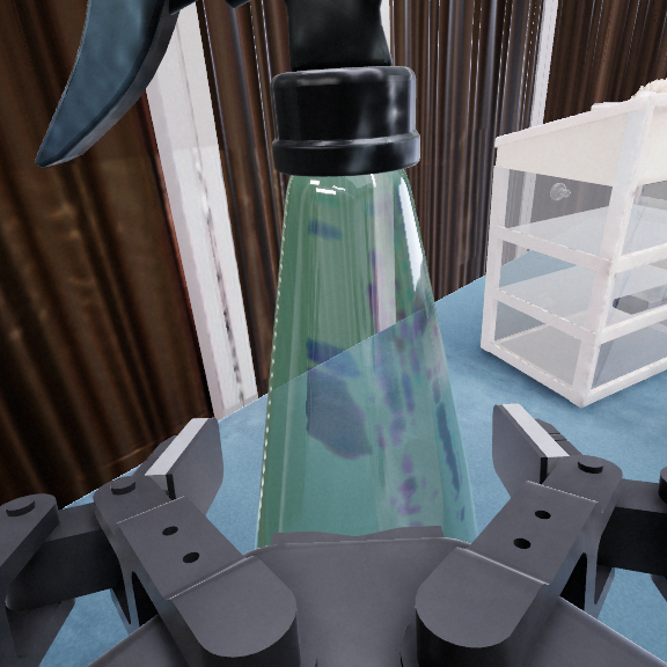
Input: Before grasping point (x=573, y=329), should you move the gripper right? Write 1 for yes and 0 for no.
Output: 1
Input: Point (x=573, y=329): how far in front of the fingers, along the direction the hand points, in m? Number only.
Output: 0.256
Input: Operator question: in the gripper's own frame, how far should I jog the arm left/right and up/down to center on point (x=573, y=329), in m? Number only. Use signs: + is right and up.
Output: [0.190, -0.020]
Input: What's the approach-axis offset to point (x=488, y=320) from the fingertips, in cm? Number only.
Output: 35.3
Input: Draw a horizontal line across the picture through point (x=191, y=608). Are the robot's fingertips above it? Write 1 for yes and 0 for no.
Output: 1
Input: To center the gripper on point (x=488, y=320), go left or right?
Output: right
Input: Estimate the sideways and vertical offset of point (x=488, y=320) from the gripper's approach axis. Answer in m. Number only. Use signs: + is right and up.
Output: [0.144, -0.030]
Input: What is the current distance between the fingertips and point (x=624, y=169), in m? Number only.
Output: 0.303
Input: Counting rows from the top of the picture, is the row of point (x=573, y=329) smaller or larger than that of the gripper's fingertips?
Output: smaller
